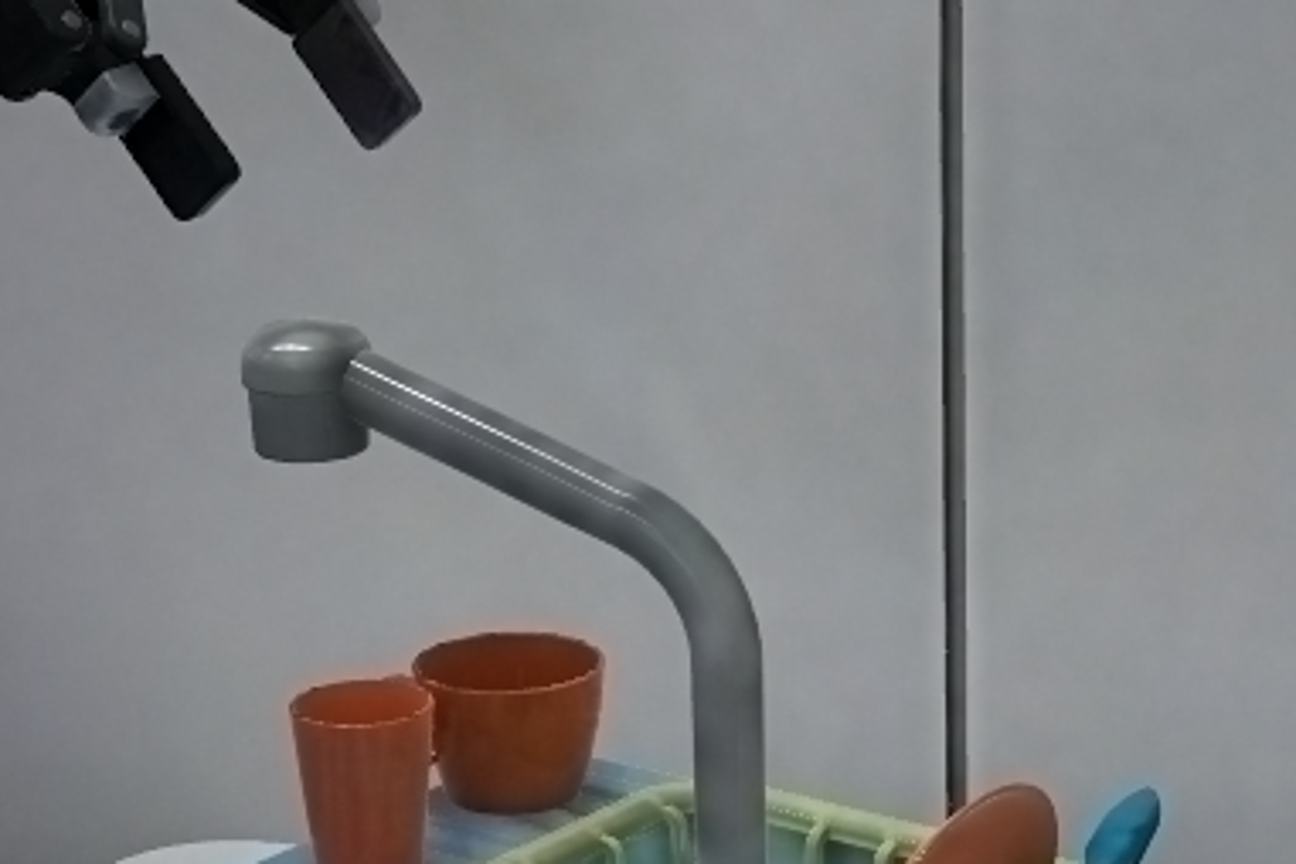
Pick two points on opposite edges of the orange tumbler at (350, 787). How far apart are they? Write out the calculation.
True size ≈ 3.5 cm
Edge pixels: (303, 787), (427, 787)
Size in pixels = 427 - 303 = 124 px
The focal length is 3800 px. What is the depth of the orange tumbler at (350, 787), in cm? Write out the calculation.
Distance = focal length × true size / size in pixels = 3800 × 3.5 / 124 = 107.3 cm
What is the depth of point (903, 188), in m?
1.25
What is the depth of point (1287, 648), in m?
1.25
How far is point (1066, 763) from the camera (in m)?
1.30
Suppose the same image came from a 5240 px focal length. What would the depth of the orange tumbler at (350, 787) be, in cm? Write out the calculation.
Distance = focal length × true size / size in pixels = 5240 × 3.5 / 124 = 147.9 cm
